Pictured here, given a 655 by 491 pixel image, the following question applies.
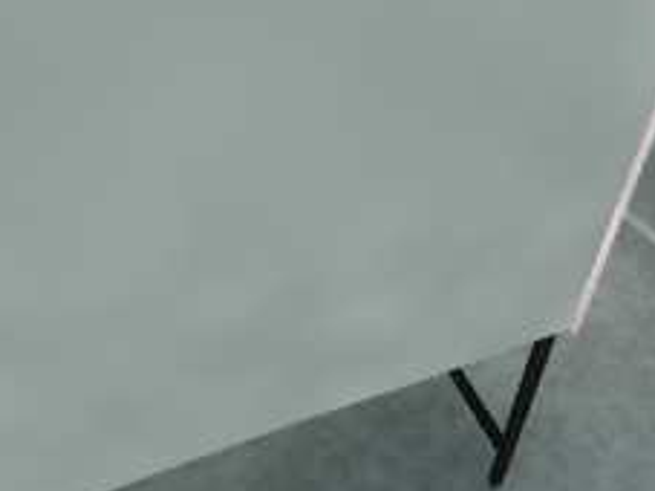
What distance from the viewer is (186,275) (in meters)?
0.686

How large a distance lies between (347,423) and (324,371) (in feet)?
2.889

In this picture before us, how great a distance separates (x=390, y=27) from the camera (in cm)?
57.6

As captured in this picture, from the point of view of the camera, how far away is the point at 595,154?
0.811m

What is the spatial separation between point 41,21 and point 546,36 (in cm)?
53.4

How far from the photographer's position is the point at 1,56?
493 millimetres

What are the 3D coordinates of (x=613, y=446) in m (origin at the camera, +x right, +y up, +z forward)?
(0.876, -0.604, 1.641)

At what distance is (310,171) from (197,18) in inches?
8.18

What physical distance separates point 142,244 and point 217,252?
0.082 metres

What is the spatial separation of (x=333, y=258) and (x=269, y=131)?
0.210m

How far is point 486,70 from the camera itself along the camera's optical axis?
2.126 ft

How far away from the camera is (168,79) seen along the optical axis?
0.543 m

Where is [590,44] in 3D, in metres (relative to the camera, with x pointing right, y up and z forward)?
(0.347, 0.265, 0.674)

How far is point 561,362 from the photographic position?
1877 mm

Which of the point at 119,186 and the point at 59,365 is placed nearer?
the point at 119,186

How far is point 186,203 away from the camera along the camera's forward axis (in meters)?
0.628

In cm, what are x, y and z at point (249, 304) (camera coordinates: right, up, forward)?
(-9.2, -7.2, 74.7)

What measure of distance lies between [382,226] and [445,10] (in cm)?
28.8

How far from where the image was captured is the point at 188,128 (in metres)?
0.578
